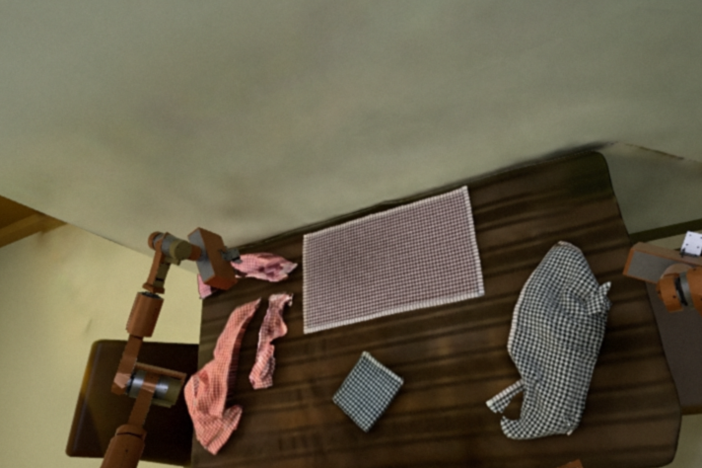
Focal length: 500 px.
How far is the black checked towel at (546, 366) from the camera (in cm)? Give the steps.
True span: about 42.1 cm
Edges: (525, 439), (581, 252)
Apparent span = sqrt((581 - 525)^2 + (439 - 252)^2) = 195 px
Depth = focal length * true span / apparent span = 500 * 42.1 / 195 = 107.9 cm
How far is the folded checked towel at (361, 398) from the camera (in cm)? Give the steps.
True span: about 16.3 cm
Edges: (348, 417), (385, 366)
Apparent span = sqrt((385 - 348)^2 + (417 - 366)^2) = 63 px
Depth = focal length * true span / apparent span = 500 * 16.3 / 63 = 129.4 cm
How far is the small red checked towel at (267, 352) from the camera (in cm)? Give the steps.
True span: about 28.2 cm
Edges: (258, 388), (284, 291)
Apparent span = sqrt((284 - 258)^2 + (388 - 291)^2) = 100 px
Depth = focal length * true span / apparent span = 500 * 28.2 / 100 = 141.0 cm
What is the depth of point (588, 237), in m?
1.13
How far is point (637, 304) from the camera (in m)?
1.05
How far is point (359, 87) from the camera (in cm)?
98.9
